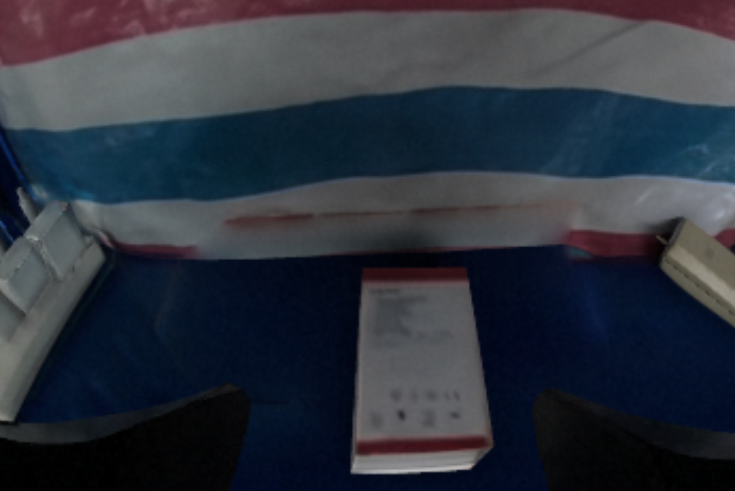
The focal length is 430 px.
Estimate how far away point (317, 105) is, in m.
0.245
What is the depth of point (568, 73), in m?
0.245
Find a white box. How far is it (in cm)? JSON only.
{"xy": [408, 400], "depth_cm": 21.3}
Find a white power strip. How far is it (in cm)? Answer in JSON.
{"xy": [60, 277], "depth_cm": 27.6}
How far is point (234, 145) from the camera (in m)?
0.260
